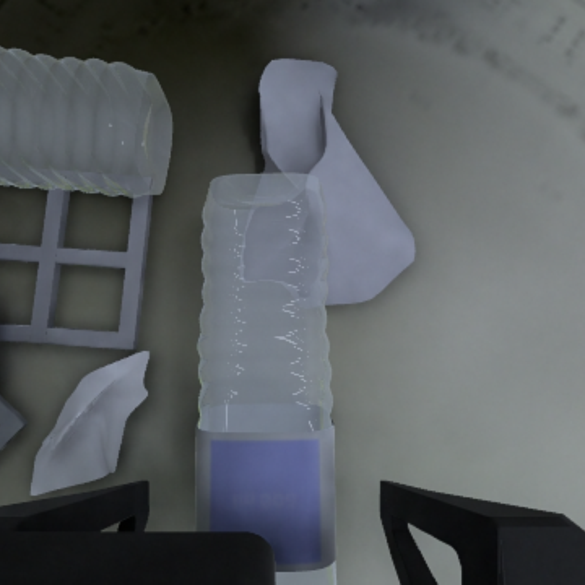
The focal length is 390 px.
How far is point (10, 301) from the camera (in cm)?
19.2
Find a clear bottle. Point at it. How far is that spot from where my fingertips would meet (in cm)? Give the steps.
Where the fingertips would meet: pixel (264, 498), depth ≈ 15.0 cm
Clear bottle: pixel (244, 447), depth ≈ 13.5 cm
Forward = object depth - fingertip depth = 13.5 - 15.0 = -1.5 cm
Right of the fingertips ≈ -0.7 cm
Down from the fingertips ≈ -2.6 cm
Straight-line distance = sqrt(forward^2 + right^2 + down^2) = sqrt((-1.5)^2 + (-0.7)^2 + (-2.6)^2) = 3.1 cm
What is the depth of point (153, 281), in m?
0.194
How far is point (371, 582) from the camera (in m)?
0.181
